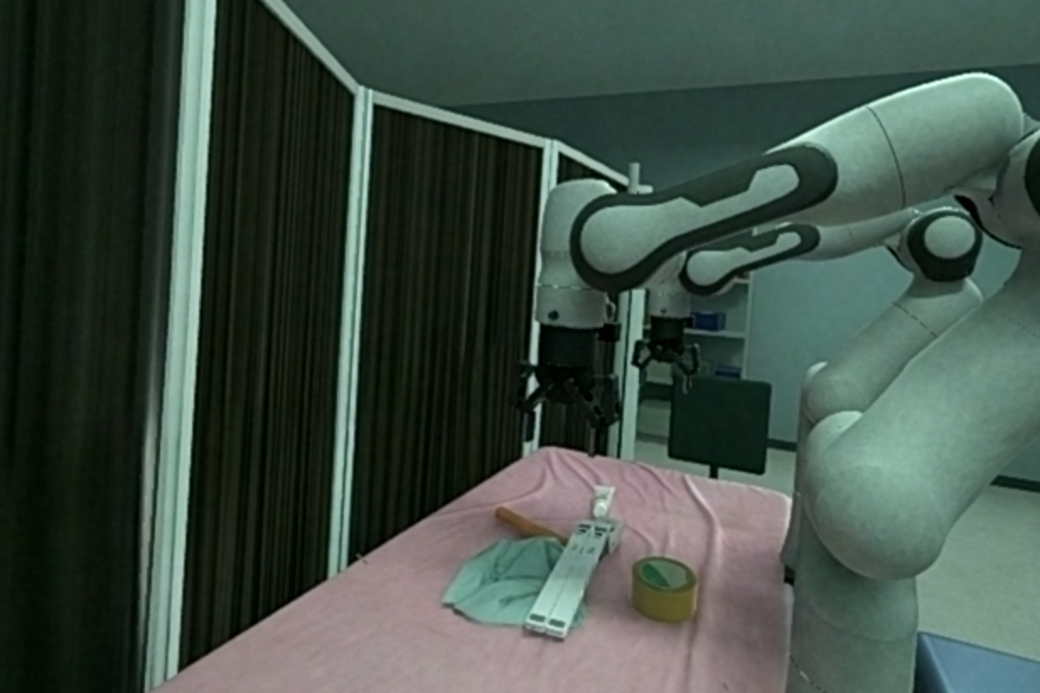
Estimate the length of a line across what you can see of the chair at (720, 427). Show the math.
Physical span ≈ 37.7 cm
Edges: (669, 423), (768, 431)
Span in pixels = √((768 − 669)² + (431 − 423)²) = 99 px
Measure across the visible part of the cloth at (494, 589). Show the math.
Physical span ≈ 15.3 cm
Edges: (478, 621), (520, 539)
Span in pixels = √((520 − 478)² + (621 − 539)²) = 92 px
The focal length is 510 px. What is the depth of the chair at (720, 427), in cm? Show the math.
Depth = focal length × physical span ÷ span in pixels = 510 × 37.7 ÷ 99 = 194.2 cm
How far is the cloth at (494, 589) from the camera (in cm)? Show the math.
Depth = focal length × physical span ÷ span in pixels = 510 × 15.3 ÷ 92 = 84.8 cm
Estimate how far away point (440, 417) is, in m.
1.613
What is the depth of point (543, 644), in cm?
72.6
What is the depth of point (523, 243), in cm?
176.4
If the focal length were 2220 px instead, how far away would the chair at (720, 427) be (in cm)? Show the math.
Depth = focal length × physical span ÷ span in pixels = 2220 × 37.7 ÷ 99 = 845.4 cm
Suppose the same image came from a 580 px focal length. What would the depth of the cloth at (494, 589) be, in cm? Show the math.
Depth = focal length × physical span ÷ span in pixels = 580 × 15.3 ÷ 92 = 96.5 cm
